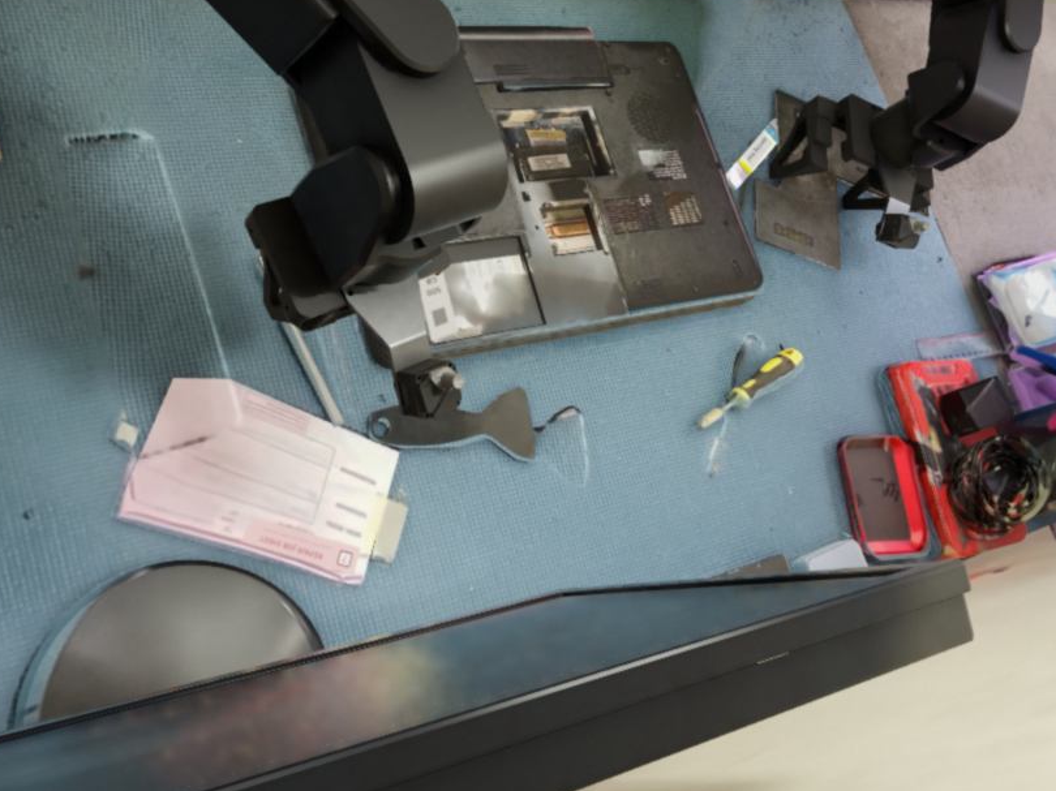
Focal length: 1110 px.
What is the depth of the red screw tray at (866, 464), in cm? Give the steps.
True size ≈ 10.8 cm
Edges: (868, 435), (899, 558)
Size in pixels = √((899 - 868)² + (558 - 435)²) = 127 px
Depth = focal length × true size / size in pixels = 1110 × 10.8 / 127 = 94.4 cm
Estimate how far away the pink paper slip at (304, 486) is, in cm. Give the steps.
True size ≈ 17.8 cm
Edges: (146, 442), (406, 515)
Size in pixels = √((406 - 146)² + (515 - 442)²) = 270 px
Depth = focal length × true size / size in pixels = 1110 × 17.8 / 270 = 73.2 cm
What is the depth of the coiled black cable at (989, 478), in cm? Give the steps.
True size ≈ 8.4 cm
Edges: (967, 448), (1022, 523)
Size in pixels = √((1022 - 967)² + (523 - 448)²) = 93 px
Depth = focal length × true size / size in pixels = 1110 × 8.4 / 93 = 100.3 cm
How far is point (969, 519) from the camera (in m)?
0.972
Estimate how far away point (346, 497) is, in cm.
73.3
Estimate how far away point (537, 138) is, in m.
0.901
